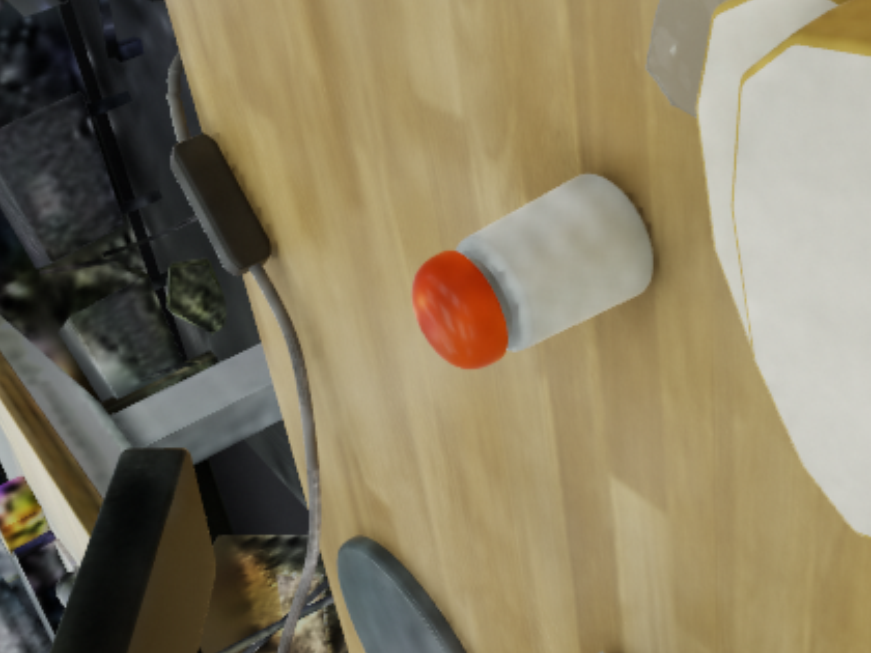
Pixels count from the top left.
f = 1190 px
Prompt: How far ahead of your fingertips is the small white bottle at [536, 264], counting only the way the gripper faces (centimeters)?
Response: The small white bottle at [536, 264] is 12.0 cm ahead.

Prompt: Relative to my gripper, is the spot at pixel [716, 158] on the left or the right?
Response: Right!

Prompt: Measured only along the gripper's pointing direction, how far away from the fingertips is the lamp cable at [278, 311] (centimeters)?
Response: Roughly 31.3 cm ahead of the tips.

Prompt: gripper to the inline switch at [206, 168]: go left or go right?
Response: Left, as far as I can tell.

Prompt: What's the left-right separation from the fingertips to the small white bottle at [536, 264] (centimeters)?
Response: My estimate is 0.3 cm left.

